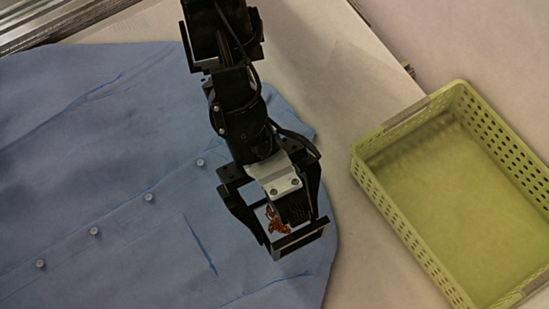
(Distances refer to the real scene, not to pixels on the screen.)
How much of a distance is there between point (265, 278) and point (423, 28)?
444 mm

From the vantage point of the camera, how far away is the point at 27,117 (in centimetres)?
88.3

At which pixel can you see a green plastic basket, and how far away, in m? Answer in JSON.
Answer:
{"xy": [424, 186], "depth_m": 0.828}

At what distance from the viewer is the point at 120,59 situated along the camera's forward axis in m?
0.927

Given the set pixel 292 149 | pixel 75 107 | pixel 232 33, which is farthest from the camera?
pixel 75 107

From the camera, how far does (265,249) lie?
0.789 metres

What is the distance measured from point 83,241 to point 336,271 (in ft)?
1.193

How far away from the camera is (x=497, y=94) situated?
775mm

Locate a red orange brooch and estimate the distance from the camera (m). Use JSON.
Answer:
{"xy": [278, 225], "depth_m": 0.679}

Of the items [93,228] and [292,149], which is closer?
[292,149]

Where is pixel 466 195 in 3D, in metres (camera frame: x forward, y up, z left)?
(0.821, -0.059, -0.282)

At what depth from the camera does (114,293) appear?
0.771 metres

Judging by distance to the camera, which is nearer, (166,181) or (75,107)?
(166,181)

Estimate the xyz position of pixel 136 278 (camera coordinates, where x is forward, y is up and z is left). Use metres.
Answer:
(0.779, -0.172, 0.192)

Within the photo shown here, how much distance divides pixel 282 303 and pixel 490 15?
0.461 metres

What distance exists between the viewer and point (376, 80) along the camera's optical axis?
908 millimetres

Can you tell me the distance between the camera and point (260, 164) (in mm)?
614

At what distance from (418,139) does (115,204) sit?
46.9 cm

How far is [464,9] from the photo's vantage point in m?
0.746
